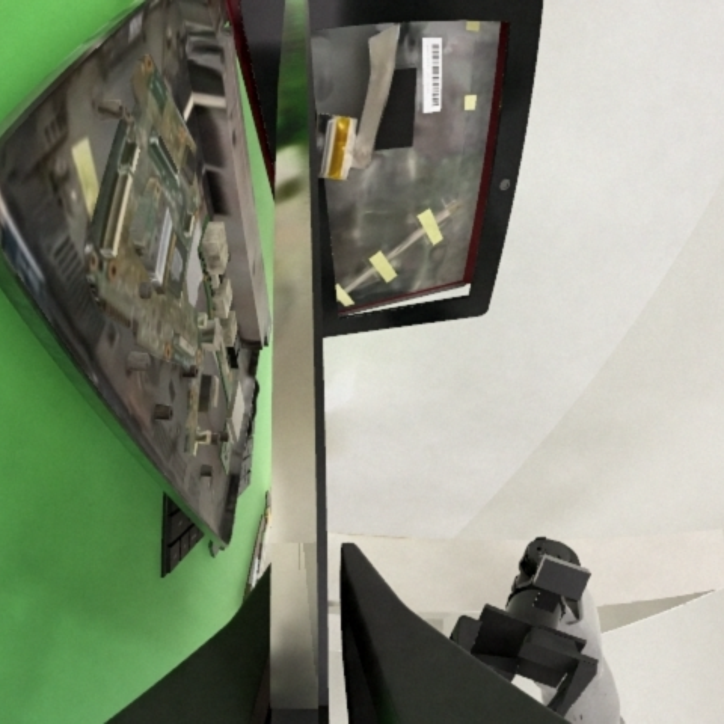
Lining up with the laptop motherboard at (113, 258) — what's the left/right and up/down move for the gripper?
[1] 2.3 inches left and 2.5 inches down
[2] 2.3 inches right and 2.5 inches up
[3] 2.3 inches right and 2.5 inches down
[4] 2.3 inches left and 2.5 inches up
4
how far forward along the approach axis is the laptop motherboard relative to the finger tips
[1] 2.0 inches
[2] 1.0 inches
1
